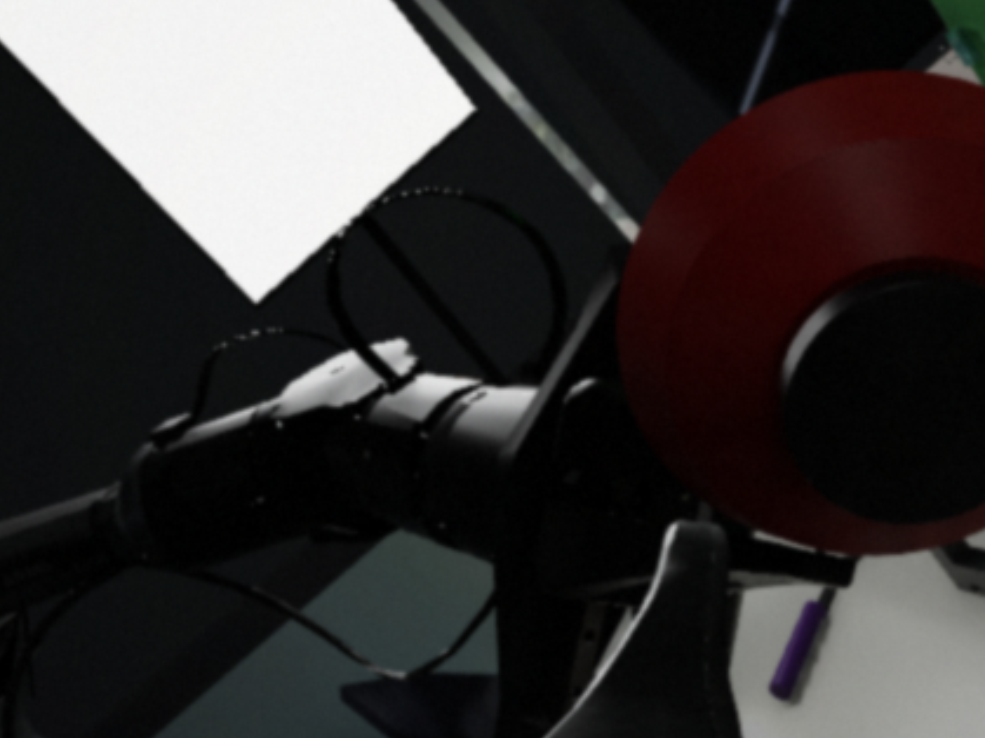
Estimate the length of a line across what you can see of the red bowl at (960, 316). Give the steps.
True span ≈ 9.5 cm
Edges: (823, 552), (919, 73)
Span in the image = √((919 - 823)² + (552 - 73)²) = 489 px
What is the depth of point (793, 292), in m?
0.171
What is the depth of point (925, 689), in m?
0.614
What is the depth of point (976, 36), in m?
0.858
